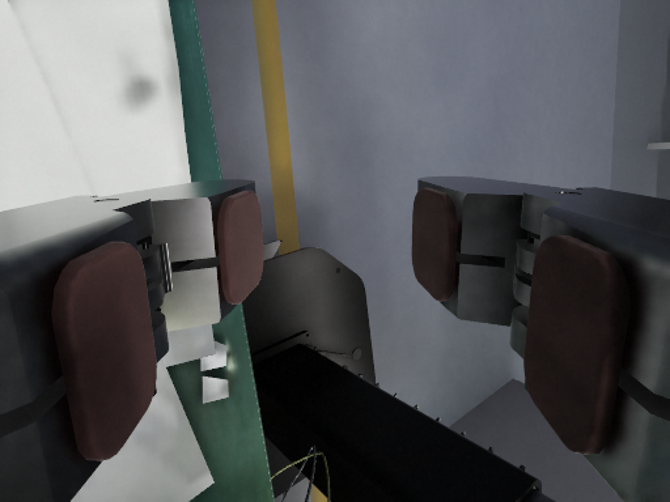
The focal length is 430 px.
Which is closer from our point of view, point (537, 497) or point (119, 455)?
point (119, 455)

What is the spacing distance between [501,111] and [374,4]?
695mm

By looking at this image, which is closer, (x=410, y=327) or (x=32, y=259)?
(x=32, y=259)

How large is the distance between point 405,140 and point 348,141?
0.23m

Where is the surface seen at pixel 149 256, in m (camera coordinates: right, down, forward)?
(-0.040, 0.001, 0.093)

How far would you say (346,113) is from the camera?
1.21 metres

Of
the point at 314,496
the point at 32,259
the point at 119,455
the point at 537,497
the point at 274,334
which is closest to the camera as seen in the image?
the point at 32,259

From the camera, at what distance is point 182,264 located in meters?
0.11

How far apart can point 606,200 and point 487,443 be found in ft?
5.91

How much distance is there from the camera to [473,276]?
109mm

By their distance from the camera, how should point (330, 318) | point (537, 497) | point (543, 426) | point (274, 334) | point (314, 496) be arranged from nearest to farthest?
point (537, 497) < point (274, 334) < point (330, 318) < point (314, 496) < point (543, 426)

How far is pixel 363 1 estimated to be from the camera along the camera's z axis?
1189 mm

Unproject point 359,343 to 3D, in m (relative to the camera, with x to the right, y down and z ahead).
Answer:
(0.057, 0.218, 1.026)

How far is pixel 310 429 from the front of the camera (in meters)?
0.66

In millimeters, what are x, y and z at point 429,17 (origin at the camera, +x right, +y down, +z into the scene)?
(294, -724, 1348)

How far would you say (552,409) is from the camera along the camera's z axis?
0.221 feet

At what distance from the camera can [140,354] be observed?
0.07 metres

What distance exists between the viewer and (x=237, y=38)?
99.6 cm

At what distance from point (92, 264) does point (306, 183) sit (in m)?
1.13

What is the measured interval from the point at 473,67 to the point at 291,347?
1182 mm

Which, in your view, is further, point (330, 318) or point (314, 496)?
point (314, 496)

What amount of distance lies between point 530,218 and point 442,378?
170.3 cm

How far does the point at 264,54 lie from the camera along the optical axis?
1040 mm
